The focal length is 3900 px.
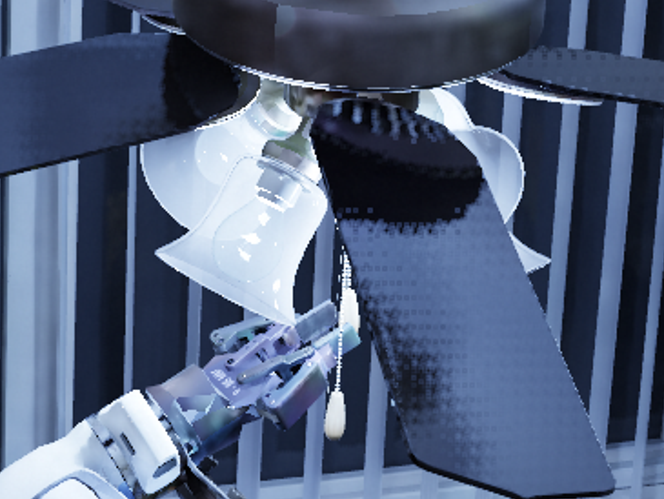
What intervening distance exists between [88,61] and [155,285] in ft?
5.525

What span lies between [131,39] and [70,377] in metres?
1.681

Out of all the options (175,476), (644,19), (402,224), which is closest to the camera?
(402,224)

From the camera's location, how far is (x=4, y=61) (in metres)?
3.005

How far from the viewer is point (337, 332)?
3.231 m

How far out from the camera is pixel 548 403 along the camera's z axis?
8.654 ft

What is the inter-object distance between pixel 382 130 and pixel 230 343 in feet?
1.285

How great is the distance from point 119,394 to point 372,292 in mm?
2060

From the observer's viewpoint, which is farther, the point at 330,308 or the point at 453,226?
the point at 330,308

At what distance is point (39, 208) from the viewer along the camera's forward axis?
457.2cm

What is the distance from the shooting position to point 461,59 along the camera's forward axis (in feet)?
9.682

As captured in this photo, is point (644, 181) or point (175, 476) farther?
point (644, 181)

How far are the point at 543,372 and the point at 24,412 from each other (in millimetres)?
2085

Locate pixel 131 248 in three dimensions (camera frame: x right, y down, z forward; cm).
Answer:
(-23.1, -0.1, 451.2)

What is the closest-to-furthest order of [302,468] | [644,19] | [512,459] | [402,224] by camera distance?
[512,459], [402,224], [644,19], [302,468]

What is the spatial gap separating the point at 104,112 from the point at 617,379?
6.790ft

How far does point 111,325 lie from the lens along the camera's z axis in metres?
4.697

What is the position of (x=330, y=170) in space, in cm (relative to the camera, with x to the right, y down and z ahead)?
(-0.1, -5.8, 285.9)

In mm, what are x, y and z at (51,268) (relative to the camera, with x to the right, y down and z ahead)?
(-330, 23, 4614)

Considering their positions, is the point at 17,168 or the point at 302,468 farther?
the point at 302,468

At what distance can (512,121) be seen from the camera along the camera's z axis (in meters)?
4.632

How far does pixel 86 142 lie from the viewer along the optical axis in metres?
2.933

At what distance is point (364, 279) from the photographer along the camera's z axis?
272.3 centimetres
